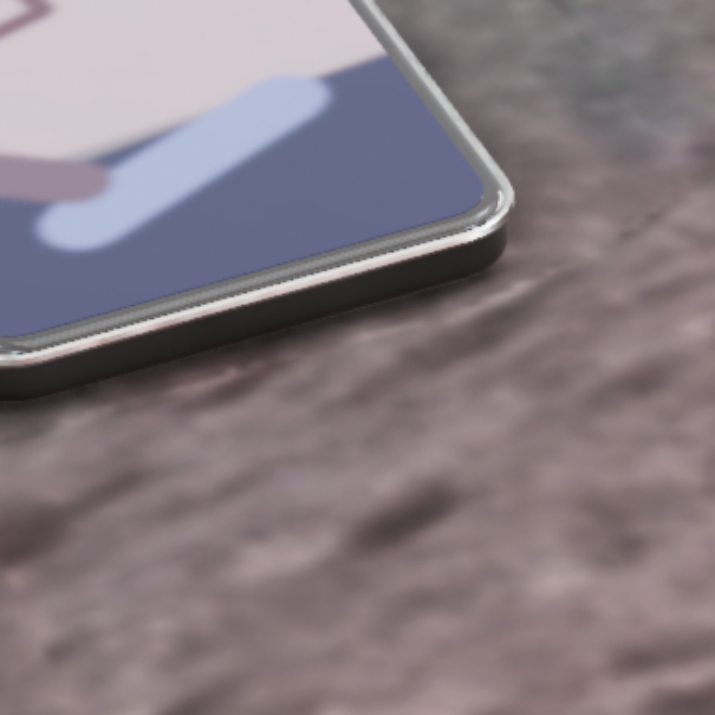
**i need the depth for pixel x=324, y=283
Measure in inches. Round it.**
23

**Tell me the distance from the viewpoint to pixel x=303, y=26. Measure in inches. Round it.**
24

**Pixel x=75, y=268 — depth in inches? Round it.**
23

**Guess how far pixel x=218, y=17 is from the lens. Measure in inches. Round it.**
24

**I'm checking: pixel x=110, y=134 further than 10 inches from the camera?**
yes

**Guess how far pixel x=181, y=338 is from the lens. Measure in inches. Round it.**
23

